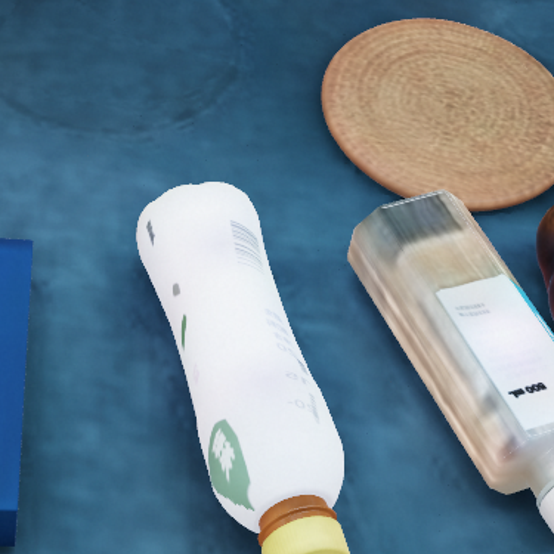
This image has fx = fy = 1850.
Operator: Judge whether the clear bottle @ x=409, y=260 lies more than 40 centimetres away from the camera.
Robot: Yes.
Operator: closer to camera: the woven mat @ x=498, y=115 or the white bottle @ x=213, y=277?
Robot: The white bottle.
Operator: Checking: how far is the spot at x=463, y=384 from my camera right now? Round it. Don't use digits.
Robot: Ninety-three centimetres.
Operator: From the camera, how far is the spot at x=469, y=446? Round it. Don't use digits.
Robot: Ninety-three centimetres.
Operator: What distance is the spot at x=282, y=356 from the camera at? Round it. Don't use digits.
Robot: Ninety centimetres.
Operator: what depth is the spot at x=412, y=308 at
Round it. Don't use digits.
Robot: Ninety-six centimetres.
